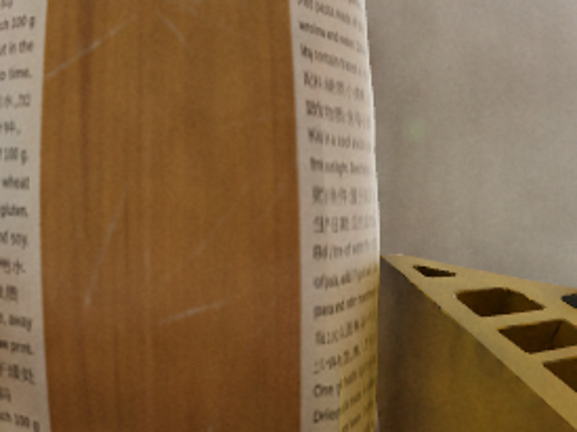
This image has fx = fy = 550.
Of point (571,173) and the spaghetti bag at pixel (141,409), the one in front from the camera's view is the spaghetti bag at pixel (141,409).
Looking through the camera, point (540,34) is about 12.4 cm away.
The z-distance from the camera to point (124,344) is 6.8 cm.
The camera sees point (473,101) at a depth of 12.9 cm.
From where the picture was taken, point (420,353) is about 7.9 cm away.
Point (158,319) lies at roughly 6.8 cm from the camera.
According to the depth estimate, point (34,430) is 6.7 cm from the camera.
